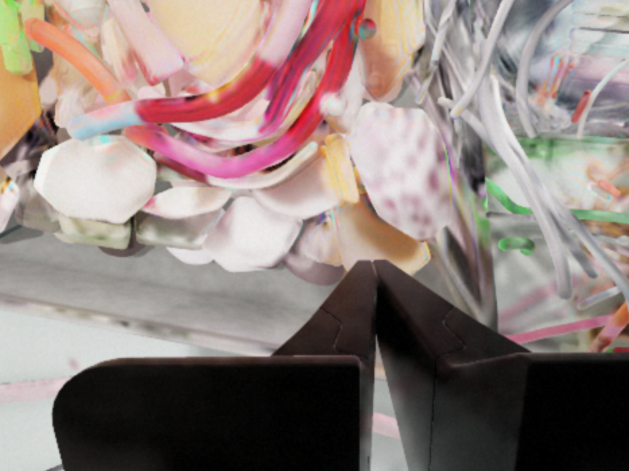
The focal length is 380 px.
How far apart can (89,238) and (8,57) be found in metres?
0.078

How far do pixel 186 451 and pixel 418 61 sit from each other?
0.603 feet

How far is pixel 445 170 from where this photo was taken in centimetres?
15.4

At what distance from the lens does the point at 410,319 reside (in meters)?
0.071

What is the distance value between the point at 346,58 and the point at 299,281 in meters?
0.103

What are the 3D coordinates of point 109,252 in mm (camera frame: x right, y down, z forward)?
(-92, 5, 181)

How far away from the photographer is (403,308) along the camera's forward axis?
0.247 feet

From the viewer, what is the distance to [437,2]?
0.154m

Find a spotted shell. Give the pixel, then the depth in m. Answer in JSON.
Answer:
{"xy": [407, 201], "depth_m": 0.153}

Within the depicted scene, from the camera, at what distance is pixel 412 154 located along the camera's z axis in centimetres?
15.2

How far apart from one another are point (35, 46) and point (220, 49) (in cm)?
7.9

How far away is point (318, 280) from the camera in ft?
0.571

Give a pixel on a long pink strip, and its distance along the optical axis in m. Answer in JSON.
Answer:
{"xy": [50, 388], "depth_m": 0.185}

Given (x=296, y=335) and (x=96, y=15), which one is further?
(x=96, y=15)

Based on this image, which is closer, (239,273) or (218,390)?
(218,390)

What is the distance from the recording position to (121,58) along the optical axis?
14.7cm

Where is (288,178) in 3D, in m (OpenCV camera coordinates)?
(-0.010, -0.025, 0.158)

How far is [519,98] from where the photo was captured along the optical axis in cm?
11.8

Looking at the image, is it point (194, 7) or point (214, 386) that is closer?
point (214, 386)
